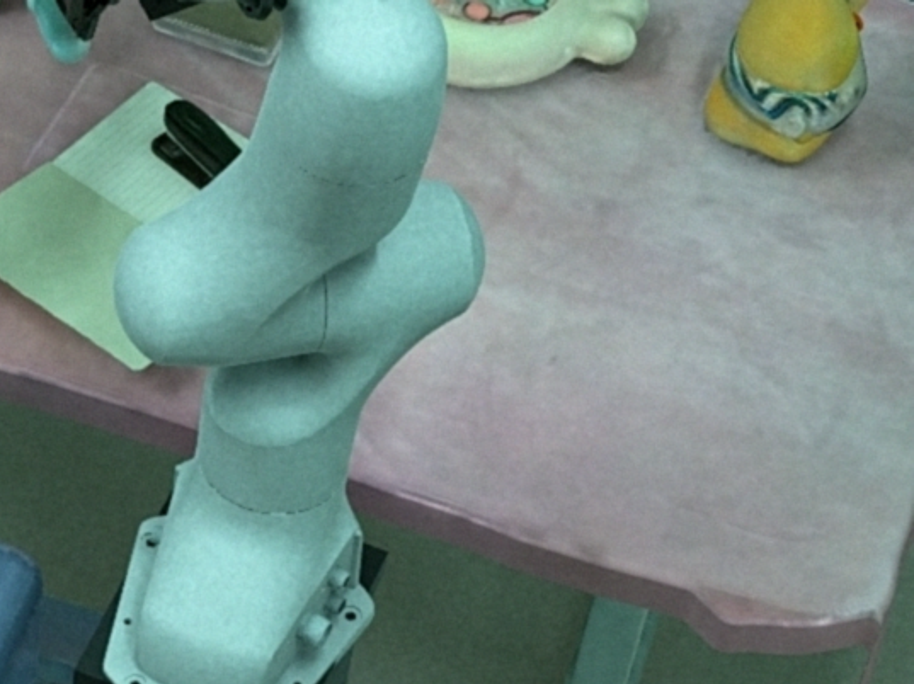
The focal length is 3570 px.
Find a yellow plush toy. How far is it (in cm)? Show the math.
Location: (768, 77)
Opposite edges: (715, 80), (865, 80)
Apparent size = 865 - 715 = 150 px
True size ~ 12.5 cm
Depth = focal length * true size / apparent size = 3570 * 12.5 / 150 = 297.5 cm
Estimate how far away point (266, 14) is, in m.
2.15
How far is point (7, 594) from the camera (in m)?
2.63
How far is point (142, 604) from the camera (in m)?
2.63
